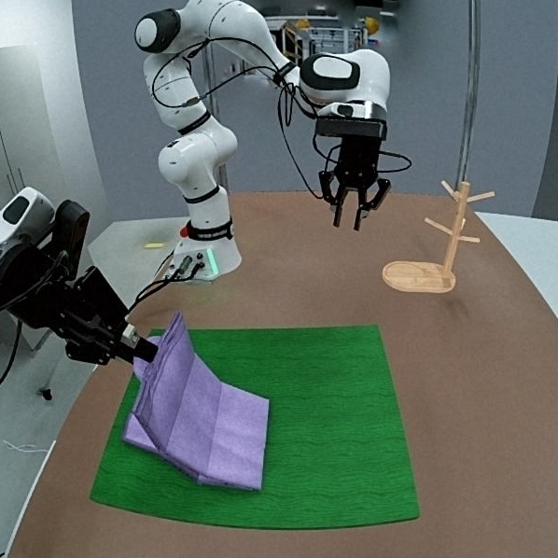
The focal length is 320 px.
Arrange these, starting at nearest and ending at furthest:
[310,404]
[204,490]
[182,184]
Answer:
[204,490] < [310,404] < [182,184]

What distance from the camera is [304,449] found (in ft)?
1.31

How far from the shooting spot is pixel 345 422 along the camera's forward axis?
431 mm

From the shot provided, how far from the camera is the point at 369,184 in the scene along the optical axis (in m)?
0.55

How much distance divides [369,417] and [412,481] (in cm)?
11.8

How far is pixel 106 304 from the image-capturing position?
0.865 feet

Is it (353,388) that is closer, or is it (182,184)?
(353,388)

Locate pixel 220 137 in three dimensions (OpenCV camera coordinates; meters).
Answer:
(-0.149, -0.358, 0.754)

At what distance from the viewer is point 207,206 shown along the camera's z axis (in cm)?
79.6

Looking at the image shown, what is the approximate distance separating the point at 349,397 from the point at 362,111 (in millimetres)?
483

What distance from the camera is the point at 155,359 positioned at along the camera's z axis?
0.30 meters

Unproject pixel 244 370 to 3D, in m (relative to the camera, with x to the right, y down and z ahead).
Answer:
(-0.059, 0.154, 0.524)

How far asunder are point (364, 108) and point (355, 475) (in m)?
0.58

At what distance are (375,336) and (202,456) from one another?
0.37m

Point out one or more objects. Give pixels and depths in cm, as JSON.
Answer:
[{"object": "wooden rack", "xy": [405, 270], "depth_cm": 87.8}, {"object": "board", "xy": [334, 455], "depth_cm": 38.8}, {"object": "folded purple cloth", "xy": [214, 411], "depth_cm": 39.4}]

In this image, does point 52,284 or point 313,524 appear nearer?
point 52,284

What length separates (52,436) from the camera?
3.979 feet

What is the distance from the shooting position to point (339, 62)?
1.607ft
